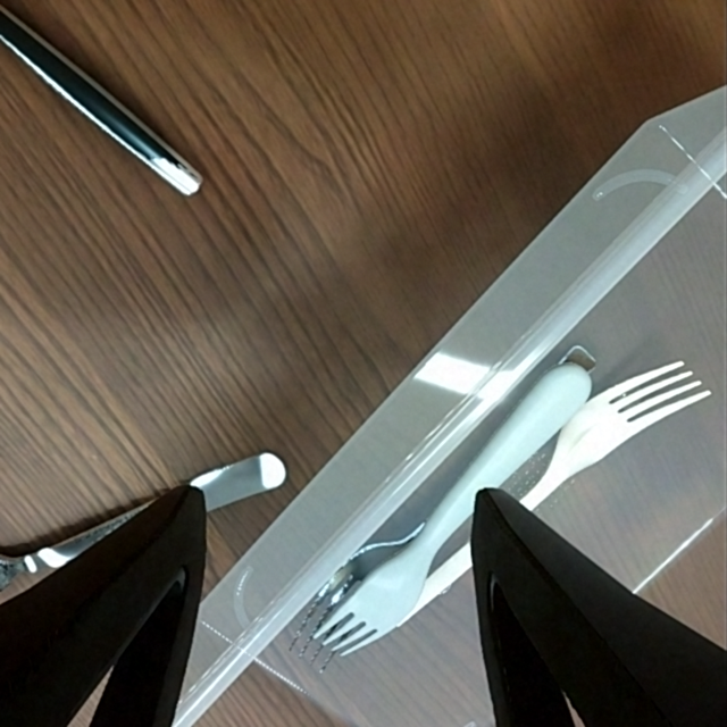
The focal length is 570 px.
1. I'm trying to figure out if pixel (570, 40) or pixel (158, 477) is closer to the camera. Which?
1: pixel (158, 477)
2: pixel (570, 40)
2
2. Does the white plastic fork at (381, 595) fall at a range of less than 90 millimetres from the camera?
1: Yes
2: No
2
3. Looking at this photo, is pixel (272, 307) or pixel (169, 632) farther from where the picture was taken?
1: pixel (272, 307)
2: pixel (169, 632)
1
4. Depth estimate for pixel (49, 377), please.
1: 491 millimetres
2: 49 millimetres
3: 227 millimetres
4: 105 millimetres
3
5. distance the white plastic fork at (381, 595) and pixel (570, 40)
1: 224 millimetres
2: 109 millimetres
1
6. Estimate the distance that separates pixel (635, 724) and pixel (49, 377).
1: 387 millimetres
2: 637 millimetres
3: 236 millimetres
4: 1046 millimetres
3
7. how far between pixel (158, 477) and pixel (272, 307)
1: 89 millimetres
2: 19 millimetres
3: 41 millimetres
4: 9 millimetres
1
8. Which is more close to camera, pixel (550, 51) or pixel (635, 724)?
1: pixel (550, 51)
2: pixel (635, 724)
2
